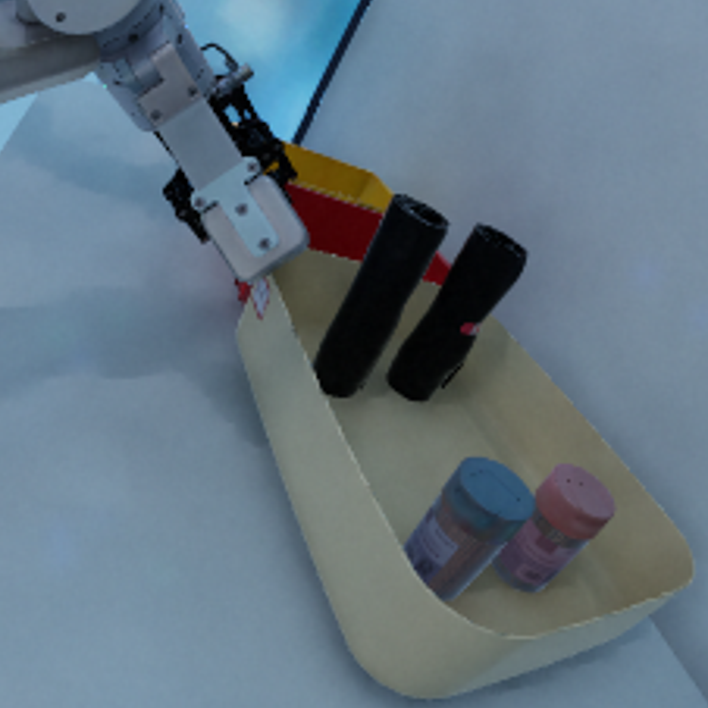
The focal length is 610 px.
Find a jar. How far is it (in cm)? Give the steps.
Position in the image: (458, 568)
Edge pixels: (416, 527), (479, 575)
Apparent size = sqrt((479 - 416)**2 + (575 - 527)**2) = 79 px
Physical size ~ 4.6 cm
Depth = focal length * physical size / apparent size = 610 * 4.6 / 79 = 35.5 cm
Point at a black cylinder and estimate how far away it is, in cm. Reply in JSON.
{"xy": [374, 305], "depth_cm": 43.9}
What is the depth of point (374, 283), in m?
0.434
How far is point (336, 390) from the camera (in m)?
0.470
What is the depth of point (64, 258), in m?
0.451
